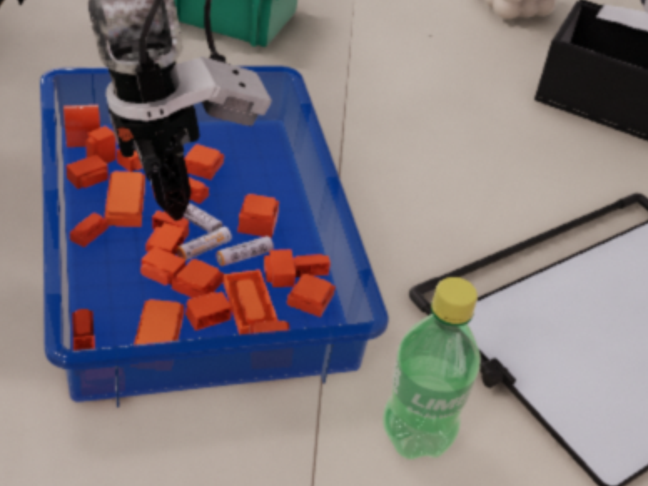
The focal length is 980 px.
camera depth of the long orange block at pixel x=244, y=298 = 0.819 m.
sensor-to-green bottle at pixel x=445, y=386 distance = 0.666 m.
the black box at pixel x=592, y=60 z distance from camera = 1.068 m.
